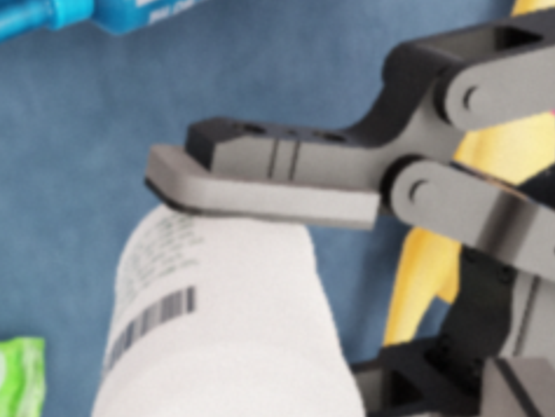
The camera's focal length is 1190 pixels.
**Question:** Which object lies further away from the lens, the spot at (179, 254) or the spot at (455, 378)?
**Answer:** It's the spot at (455, 378).

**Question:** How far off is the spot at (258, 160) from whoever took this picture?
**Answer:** Approximately 20.4 cm.

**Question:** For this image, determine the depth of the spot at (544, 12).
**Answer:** Somewhere near 23.6 cm.

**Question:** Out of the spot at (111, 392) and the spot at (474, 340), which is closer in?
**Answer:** the spot at (111, 392)

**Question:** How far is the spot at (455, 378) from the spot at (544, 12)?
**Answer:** Roughly 7.5 cm.

